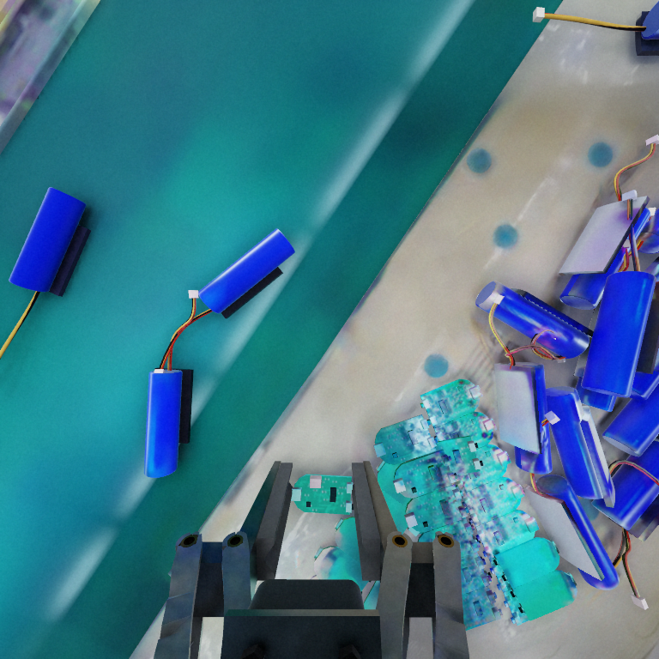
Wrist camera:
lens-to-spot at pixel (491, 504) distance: 0.191 metres
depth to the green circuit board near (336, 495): 0.182 metres
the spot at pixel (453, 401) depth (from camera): 0.192 metres
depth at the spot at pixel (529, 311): 0.173 metres
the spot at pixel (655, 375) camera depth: 0.173 metres
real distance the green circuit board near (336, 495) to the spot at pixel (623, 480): 0.185 metres
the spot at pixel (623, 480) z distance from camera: 0.181 metres
